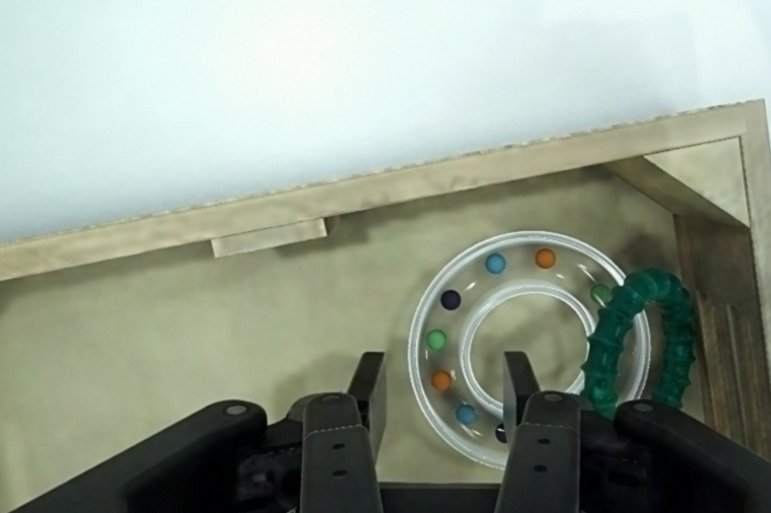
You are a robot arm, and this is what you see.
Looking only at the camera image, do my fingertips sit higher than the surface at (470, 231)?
no
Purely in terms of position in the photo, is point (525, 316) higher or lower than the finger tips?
higher
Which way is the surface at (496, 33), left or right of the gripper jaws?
right
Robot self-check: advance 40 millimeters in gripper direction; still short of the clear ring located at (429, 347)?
no
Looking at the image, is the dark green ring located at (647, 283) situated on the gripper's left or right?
right
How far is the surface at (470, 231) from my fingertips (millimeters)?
61 millimeters
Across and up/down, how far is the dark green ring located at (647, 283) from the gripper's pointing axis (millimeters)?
64 millimeters to the right, 31 millimeters up
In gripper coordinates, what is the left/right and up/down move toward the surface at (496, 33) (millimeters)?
17 millimeters to the right, 114 millimeters up
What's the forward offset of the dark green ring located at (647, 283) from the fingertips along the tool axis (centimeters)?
1.7 centimeters
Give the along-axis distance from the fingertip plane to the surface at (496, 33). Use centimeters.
4.3 centimeters
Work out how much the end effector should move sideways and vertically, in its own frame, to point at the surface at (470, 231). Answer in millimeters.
8 millimeters to the right, 45 millimeters up
